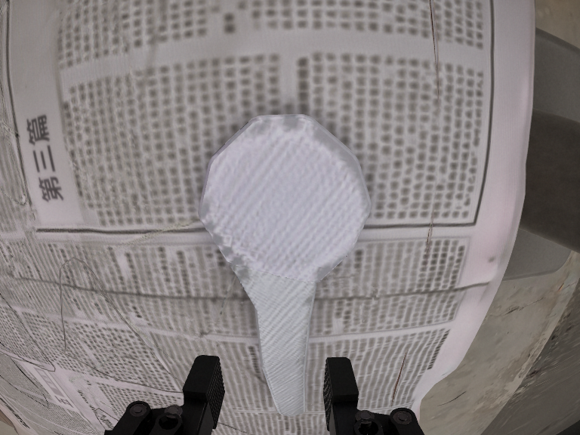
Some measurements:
Quick one: depth of the surface at <333, 423>?
Answer: 0.068 m.
Depth estimate for the white utensil located at <279, 206>, please.
Answer: 0.085 m.
Please tell me the depth of the surface at <233, 217> as seen from the camera.
Answer: 0.086 m.
Work out how far the surface at <473, 159> is from the camera's viewpoint.
Answer: 0.084 m.
